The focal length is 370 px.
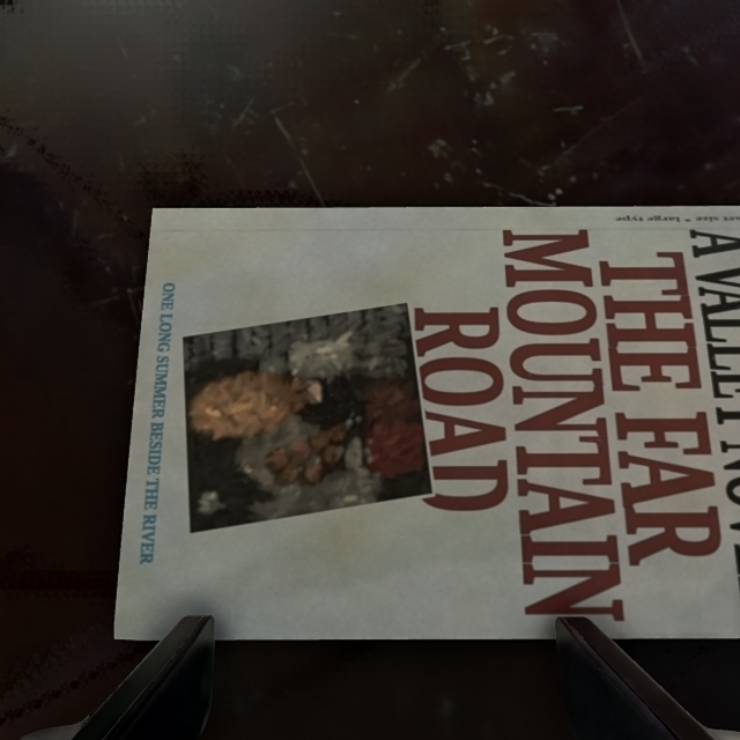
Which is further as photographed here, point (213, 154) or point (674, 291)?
point (213, 154)

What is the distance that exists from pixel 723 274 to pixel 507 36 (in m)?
0.103

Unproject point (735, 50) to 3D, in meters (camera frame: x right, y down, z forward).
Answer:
(0.123, -0.108, 0.123)

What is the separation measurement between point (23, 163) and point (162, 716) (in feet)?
0.515

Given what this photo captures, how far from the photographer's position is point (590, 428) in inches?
3.47

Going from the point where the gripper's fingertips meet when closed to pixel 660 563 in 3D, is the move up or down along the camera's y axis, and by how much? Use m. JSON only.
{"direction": "up", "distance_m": 0.024}

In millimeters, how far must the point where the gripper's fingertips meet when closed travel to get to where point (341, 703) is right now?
23

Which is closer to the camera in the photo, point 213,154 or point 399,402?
point 399,402

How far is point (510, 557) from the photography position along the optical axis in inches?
3.31

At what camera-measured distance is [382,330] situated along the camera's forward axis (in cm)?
9.2

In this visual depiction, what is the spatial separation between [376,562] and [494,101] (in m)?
0.143

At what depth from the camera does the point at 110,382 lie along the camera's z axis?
10.8 cm

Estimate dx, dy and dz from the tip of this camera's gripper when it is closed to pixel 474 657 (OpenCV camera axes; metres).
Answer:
(0.025, 0.008, 0.007)

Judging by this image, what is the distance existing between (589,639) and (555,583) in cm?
1.3

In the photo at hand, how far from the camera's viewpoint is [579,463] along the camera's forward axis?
87 millimetres

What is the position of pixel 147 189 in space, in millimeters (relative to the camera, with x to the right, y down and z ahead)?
(-71, -58, 116)

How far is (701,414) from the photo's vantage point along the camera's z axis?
0.291 feet

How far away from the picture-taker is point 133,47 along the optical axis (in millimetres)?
123

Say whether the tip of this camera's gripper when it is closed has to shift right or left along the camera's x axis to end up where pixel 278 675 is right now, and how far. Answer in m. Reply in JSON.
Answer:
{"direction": "left", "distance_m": 0.028}

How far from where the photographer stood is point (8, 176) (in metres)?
0.117

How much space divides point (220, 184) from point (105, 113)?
46mm

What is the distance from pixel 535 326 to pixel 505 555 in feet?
0.181

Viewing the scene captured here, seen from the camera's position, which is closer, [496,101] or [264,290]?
[264,290]

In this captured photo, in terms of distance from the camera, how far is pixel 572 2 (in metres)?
0.125

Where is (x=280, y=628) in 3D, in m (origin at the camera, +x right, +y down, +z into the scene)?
(-0.020, 0.058, 0.082)
